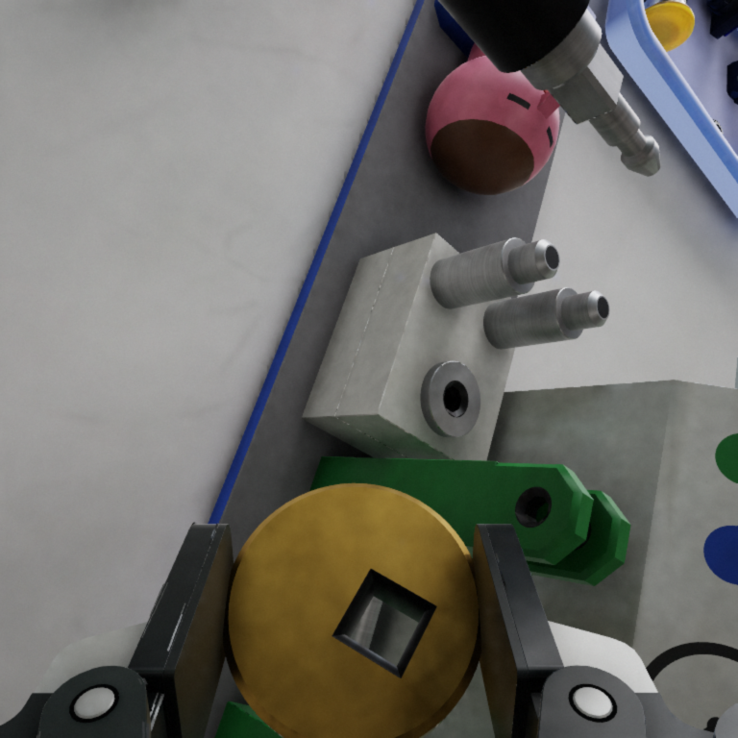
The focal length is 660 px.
The nearer to the camera, of the gold disc @ column 299, row 610 and the point at column 200, row 374, is the gold disc @ column 299, row 610.
The nearer to the camera, of the point at column 518, row 148 and the point at column 166, row 404, is the point at column 166, row 404.
Measured point to point, the point at column 166, row 404 and the point at column 161, row 66 are 0.116 m apart.
The point at column 136, row 612 appears at a camera distance of 0.204 m.
Measured in 3D, the distance from the gold disc @ column 299, row 610 to the point at column 136, row 612 is 0.110 m.
